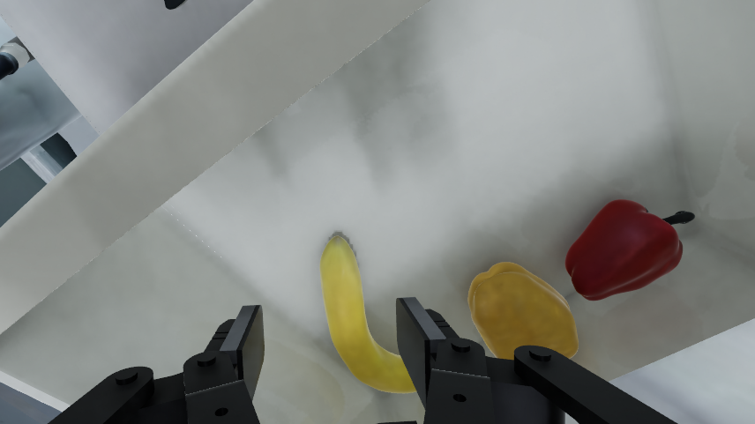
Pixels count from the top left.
Where do I need to move, side to side and up and down, to be pointing at the red bell pepper near x=629, y=241, in mm? Just the number. Use signs: + is right and up.
(218, 5)
gripper pushed 70 millimeters where it points... still short of the yellow banana near x=340, y=295?
yep
Estimate how much forward motion is left before the fingertips draw level with the red bell pepper near x=629, y=241. Answer in mm. Just the number.
121
Please give the horizontal and the vertical move that line up the jaws with the surface at x=698, y=356. Answer in mm. Just the number. Use signs: + is right and up.
(155, -18)
Give the lateral move that would center the gripper on the yellow banana near x=340, y=295. Answer in mm. Just the number. Positive means right.
13
Need to align with the surface at x=153, y=355: what's my horizontal and vertical correction, in mm? Just the number. Positive means right and up.
(-91, -39)
Does the surface at x=586, y=69 lie on the left-hand or right-hand side of the gripper?
right
